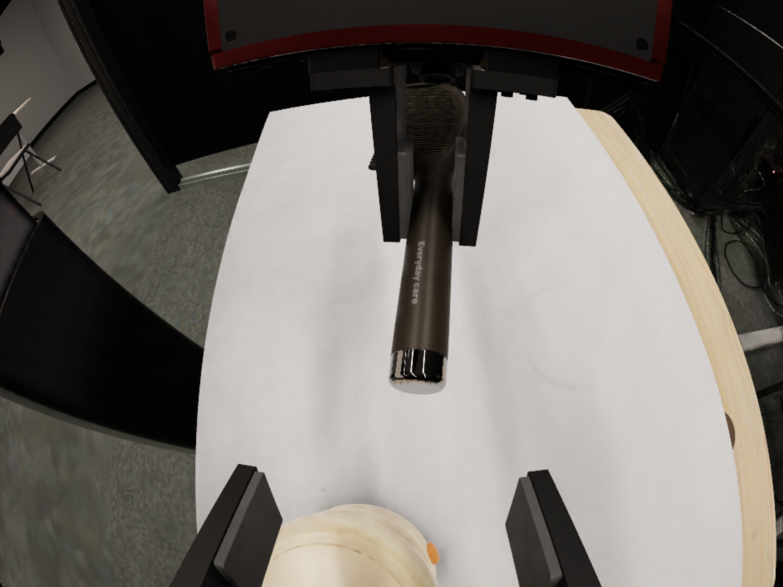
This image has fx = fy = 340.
fingertip offset to the surface at column 45, row 305: left: 323 mm / up: 29 mm / forward: 103 mm
the surface at column 589, row 352 left-right offset from the fingertips: right: 162 mm
L/R offset from the fingertips to the surface at column 183, row 443: left: 312 mm
the surface at column 183, row 443 forward offset from the jaw tips along the approach axis: 225 mm
forward gap from the gripper tips along the approach axis to the surface at column 589, row 352: 172 mm
